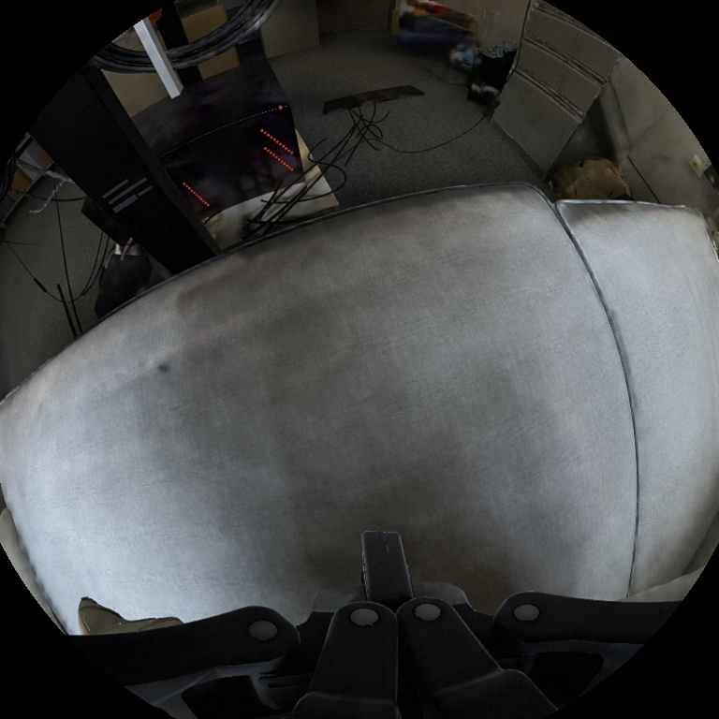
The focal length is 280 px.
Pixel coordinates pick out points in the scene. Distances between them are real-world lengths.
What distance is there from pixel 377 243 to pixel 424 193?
0.268 ft

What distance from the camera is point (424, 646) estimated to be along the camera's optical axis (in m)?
0.03

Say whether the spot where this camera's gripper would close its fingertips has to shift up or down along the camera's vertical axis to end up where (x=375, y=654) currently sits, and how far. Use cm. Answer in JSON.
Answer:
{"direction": "up", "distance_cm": 2.1}

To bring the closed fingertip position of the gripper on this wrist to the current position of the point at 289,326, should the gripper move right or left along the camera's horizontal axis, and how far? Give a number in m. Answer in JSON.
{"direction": "left", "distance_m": 0.052}

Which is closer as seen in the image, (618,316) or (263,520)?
(263,520)

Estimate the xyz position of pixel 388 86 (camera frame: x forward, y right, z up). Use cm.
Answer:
(87.2, 13.7, 131.2)

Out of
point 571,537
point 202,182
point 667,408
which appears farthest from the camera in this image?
point 202,182

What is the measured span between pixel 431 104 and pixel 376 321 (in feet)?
4.34

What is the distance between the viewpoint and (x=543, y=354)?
164mm

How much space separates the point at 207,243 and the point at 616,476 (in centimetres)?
55.8

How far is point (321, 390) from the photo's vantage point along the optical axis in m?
0.16

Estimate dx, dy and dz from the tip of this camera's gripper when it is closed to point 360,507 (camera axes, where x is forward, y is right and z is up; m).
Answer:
(0.070, -0.006, -0.022)

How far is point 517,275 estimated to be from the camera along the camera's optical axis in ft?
0.58

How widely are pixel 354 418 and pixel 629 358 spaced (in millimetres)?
269

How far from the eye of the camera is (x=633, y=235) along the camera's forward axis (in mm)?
190

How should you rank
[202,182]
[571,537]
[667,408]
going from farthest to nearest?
[202,182] → [667,408] → [571,537]

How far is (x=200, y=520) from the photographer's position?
143 mm

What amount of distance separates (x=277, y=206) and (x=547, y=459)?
2.148 ft

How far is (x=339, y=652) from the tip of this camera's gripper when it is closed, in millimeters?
57

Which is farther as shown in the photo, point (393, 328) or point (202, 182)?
point (202, 182)

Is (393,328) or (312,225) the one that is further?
(312,225)

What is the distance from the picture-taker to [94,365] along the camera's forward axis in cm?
17.2

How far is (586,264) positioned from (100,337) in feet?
1.55

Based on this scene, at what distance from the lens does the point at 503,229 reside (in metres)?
0.19

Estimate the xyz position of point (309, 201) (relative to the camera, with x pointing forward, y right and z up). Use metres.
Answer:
(0.549, -0.113, 0.354)

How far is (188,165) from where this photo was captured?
0.39 meters

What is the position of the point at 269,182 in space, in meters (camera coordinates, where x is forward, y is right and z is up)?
(0.522, -0.206, 0.405)
